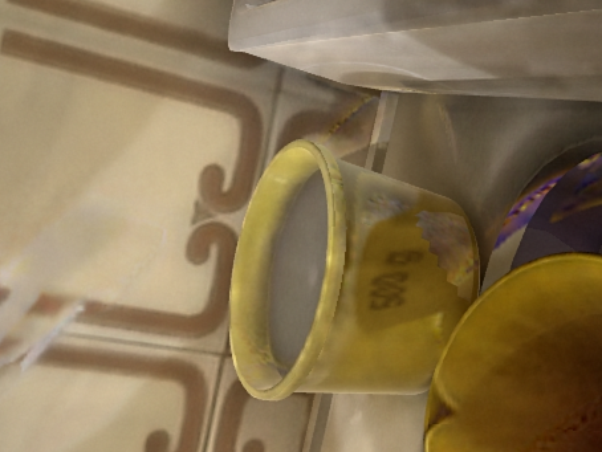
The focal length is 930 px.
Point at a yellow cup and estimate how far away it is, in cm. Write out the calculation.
Position in the image: (356, 296)
Opposite edges: (303, 392), (393, 179)
Apparent size = √((393 − 303)² + (392 − 179)²) = 231 px
Real size ≈ 10.1 cm
Distance = focal length × real size ÷ apparent size = 930 × 10.1 ÷ 231 = 40.7 cm
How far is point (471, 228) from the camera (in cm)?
41.7
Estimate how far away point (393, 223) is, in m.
0.388
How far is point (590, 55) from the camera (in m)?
0.266
